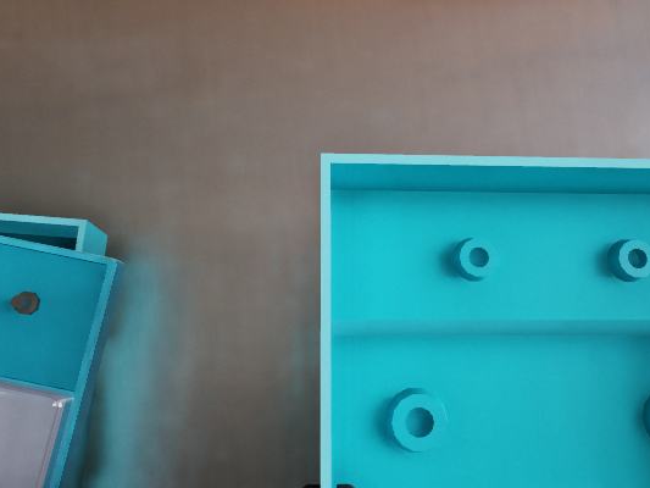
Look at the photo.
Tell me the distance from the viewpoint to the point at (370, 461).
11.3 centimeters

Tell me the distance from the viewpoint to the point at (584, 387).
11.8 centimeters

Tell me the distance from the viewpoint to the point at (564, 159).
10.1 centimeters

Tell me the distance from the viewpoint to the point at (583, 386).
11.8 centimeters

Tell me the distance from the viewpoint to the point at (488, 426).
11.5 centimeters

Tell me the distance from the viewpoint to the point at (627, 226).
11.6 centimeters

